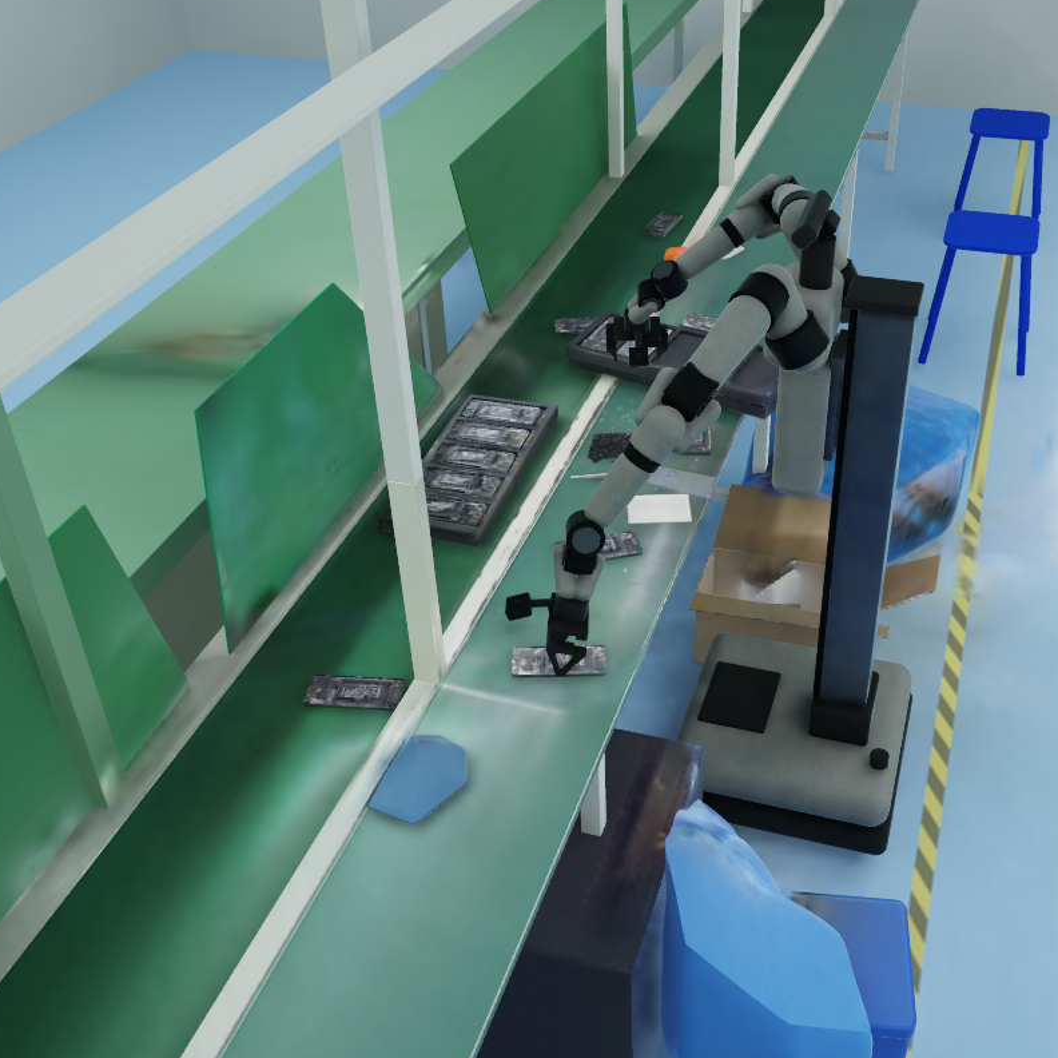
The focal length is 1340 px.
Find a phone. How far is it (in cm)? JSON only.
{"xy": [327, 685], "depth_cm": 230.8}
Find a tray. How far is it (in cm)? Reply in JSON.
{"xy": [494, 502], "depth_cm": 271.4}
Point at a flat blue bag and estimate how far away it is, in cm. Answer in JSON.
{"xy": [444, 762], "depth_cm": 211.9}
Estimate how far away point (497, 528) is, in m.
2.696
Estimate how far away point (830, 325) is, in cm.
236.5
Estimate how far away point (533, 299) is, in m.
3.544
